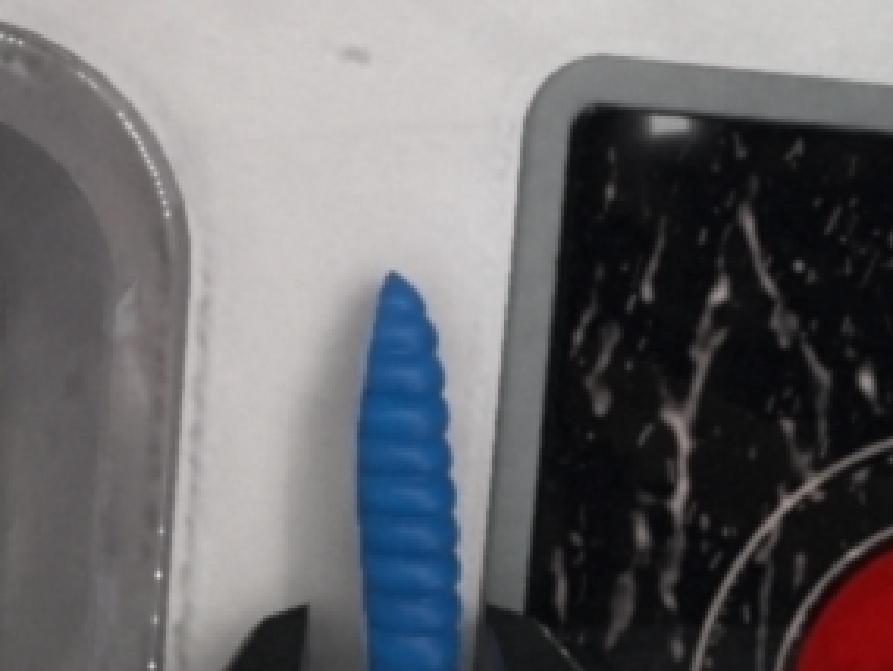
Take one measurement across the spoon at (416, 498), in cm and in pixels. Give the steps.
Real span ~ 1.5 cm
Opposite edges: (354, 503), (457, 496)
Apparent span = sqrt((457 - 354)**2 + (503 - 496)**2) = 103 px
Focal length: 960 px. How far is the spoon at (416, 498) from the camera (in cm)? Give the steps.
Distance from the camera = focal length * real span / apparent span = 960 * 1.5 / 103 = 14.0 cm
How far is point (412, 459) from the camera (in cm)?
13.4
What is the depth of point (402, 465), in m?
0.13
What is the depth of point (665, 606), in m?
0.16
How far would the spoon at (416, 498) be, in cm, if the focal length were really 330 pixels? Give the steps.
Distance from the camera = focal length * real span / apparent span = 330 * 1.5 / 103 = 4.8 cm
